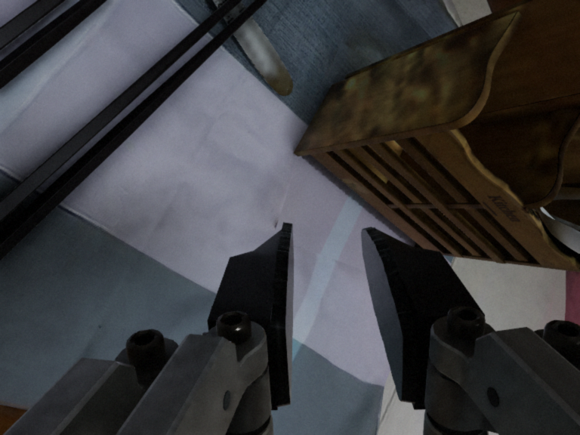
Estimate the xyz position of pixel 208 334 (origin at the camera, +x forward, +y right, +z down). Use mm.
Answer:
(71, -13, 19)

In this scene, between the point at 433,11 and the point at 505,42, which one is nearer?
the point at 505,42

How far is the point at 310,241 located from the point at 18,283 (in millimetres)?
175

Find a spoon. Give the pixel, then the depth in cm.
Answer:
[564, 234], 23.1 cm

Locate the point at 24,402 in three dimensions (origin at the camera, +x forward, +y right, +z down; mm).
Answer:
(212, -127, 89)

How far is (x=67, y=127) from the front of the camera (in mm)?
227

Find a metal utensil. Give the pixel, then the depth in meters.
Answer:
(251, 32), 0.276 meters

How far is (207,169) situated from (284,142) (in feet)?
0.196

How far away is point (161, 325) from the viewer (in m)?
0.245

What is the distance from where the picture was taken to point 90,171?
222mm

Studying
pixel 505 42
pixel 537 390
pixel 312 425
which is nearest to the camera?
pixel 537 390

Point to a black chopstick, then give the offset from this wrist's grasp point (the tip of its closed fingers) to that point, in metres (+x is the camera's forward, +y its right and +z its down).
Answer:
(65, 154), offset (0.079, -0.120, -0.036)

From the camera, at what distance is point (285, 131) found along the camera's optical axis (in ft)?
0.983

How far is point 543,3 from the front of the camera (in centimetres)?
18.9

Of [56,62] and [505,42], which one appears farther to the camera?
[56,62]

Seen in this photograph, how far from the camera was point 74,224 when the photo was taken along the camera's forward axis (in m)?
0.225

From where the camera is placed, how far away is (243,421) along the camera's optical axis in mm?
71

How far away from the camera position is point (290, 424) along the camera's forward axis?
0.289m

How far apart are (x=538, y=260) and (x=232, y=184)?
0.625 feet

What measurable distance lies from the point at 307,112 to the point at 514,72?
132mm
